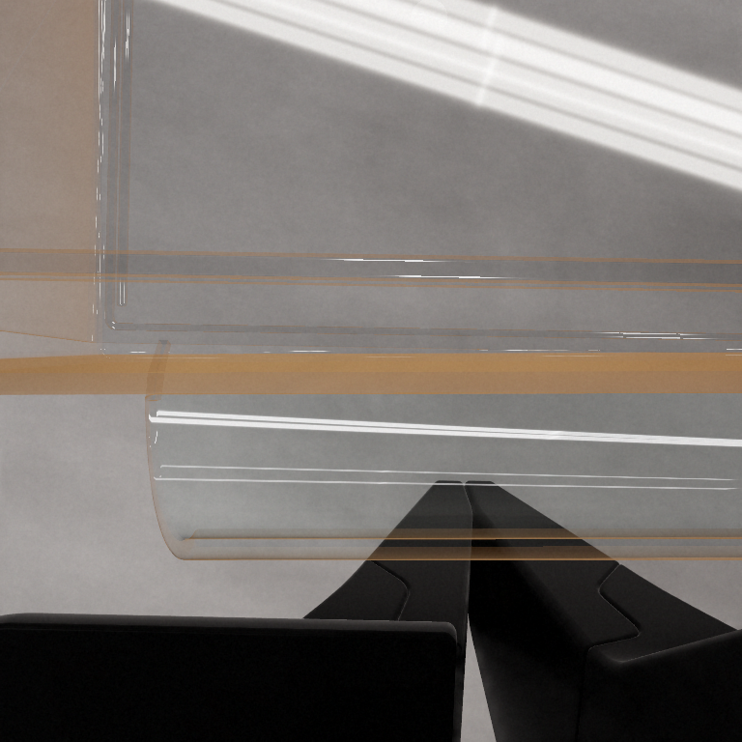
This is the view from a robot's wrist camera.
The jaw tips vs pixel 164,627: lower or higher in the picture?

higher

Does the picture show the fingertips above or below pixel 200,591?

above

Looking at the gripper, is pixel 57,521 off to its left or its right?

left

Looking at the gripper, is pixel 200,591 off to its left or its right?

left

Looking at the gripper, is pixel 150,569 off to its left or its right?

left

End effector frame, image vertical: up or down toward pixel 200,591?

down

